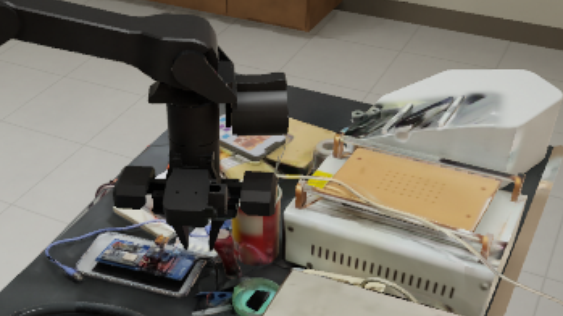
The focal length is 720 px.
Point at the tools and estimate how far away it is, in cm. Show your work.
Position in the image: (391, 120)
Endpoints: (350, 126), (456, 110)
Span in pixels = √((456 - 350)² + (126 - 110)²) = 107 px
True span ≈ 16.4 cm
Distance = focal length × true span / span in pixels = 720 × 16.4 / 107 = 110.4 cm
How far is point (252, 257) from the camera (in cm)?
101.5
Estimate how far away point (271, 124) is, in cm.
76.8
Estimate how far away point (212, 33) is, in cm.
74.0
